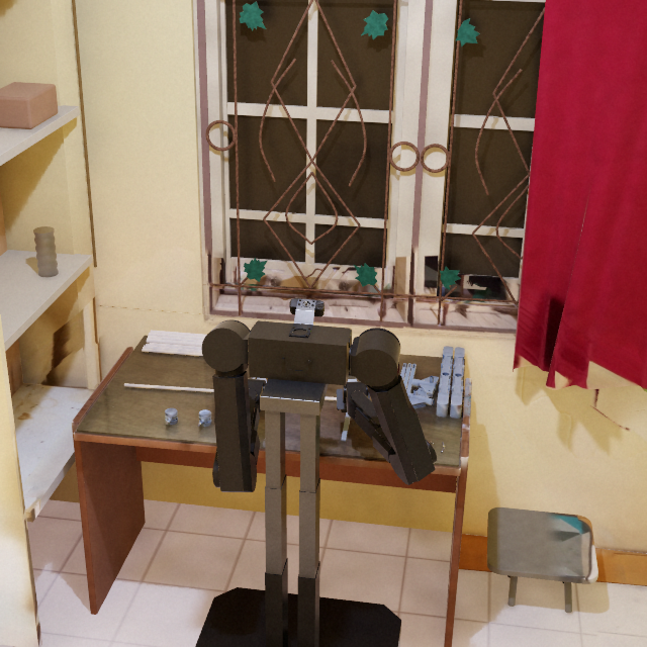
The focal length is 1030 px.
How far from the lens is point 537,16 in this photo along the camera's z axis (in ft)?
10.72

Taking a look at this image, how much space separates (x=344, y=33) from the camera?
11.097 feet

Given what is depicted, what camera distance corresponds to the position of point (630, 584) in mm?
3785

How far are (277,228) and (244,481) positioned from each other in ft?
3.89

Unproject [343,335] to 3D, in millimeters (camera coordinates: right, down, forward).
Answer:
(52, 31, 2704)

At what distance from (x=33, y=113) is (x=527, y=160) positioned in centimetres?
160.9

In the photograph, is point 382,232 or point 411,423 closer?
point 411,423

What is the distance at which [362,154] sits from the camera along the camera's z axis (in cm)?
354.3

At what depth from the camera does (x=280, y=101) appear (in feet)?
11.27

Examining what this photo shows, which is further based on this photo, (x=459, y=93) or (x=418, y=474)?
(x=459, y=93)

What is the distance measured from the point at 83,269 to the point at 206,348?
1095 mm

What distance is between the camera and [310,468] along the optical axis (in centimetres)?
271.8

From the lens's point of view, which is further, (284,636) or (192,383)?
(192,383)

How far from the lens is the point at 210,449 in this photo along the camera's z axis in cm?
317.5

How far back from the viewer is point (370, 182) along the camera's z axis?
3.58 meters

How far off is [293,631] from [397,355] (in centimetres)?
103.3

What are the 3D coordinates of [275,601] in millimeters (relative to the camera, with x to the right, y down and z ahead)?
(-136, 787, 2920)

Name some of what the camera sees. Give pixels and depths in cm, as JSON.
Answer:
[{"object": "brown box", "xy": [31, 113], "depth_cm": 317.7}, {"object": "ribbed tumbler", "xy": [44, 249], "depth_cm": 348.0}, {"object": "stool", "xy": [568, 553], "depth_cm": 363.8}, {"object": "gray base bar", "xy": [442, 406], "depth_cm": 332.8}]
